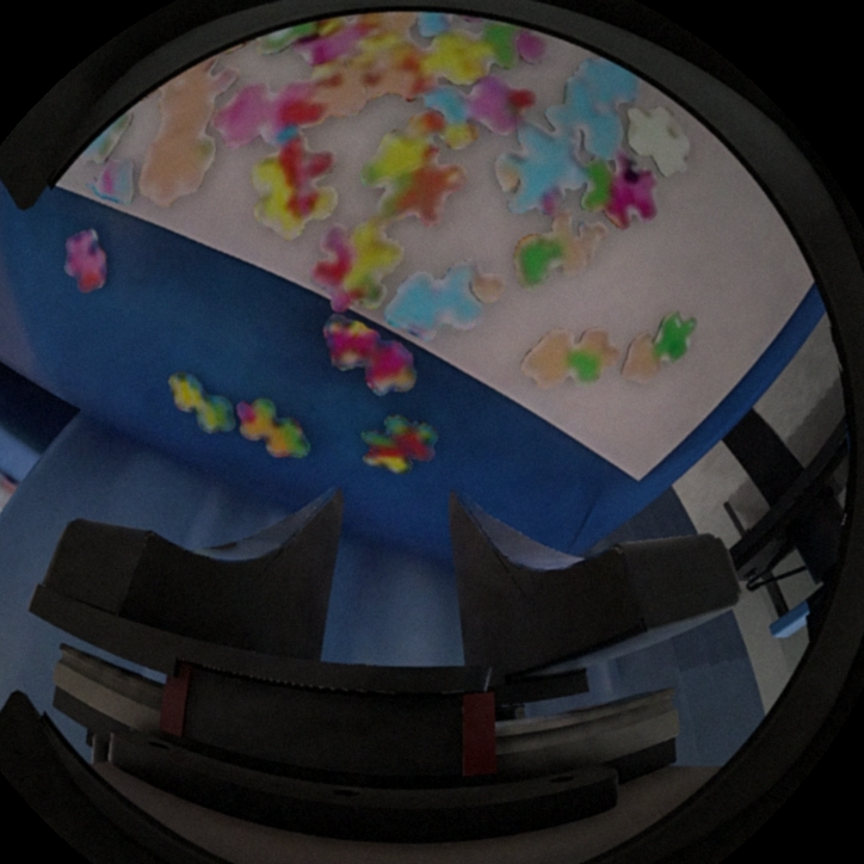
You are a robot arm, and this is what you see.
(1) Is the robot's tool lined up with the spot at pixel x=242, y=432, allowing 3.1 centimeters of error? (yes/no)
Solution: no
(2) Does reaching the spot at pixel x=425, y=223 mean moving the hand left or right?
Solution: right
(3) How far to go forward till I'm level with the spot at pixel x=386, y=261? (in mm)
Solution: 38 millimeters
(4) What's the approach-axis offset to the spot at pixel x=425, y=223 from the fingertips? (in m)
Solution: 0.040 meters
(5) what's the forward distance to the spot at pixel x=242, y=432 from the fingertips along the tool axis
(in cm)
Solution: 2.8 centimeters
